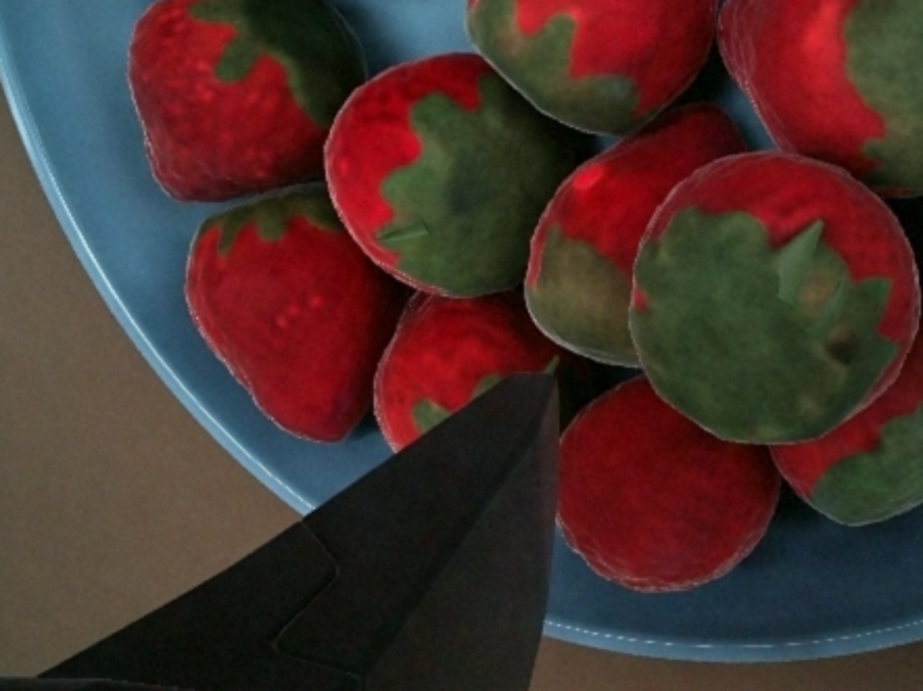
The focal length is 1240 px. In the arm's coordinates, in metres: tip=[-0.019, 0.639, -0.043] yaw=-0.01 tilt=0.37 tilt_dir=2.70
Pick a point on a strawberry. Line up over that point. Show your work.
Strawberry: at (769, 241)
Going straight down, the gripper lands at: (820, 376)
Error right in the picture ~ -0.006 m
Error up in the picture ~ 0.014 m
Picture right, in the arm's axes = (cos(yaw), sin(yaw)) = (cos(-0.01), sin(-0.01)) = (1.000, -0.010)
Picture up, in the arm's axes = (-sin(yaw), cos(yaw)) = (0.010, 1.000)
Move = error right * picture right + error up * picture up = -0.006 * (1.000, -0.010) + 0.014 * (0.010, 1.000) = (-0.006, 0.014) m
Target = tip + move = (-0.019, 0.639) + (-0.006, 0.014) = (-0.025, 0.653) m
Length of the move = sqrt((-0.006)**2 + 0.014**2) = 0.015 m
Lined up before the move (within 0.02 m)? 0.015 < 0.02, so yes
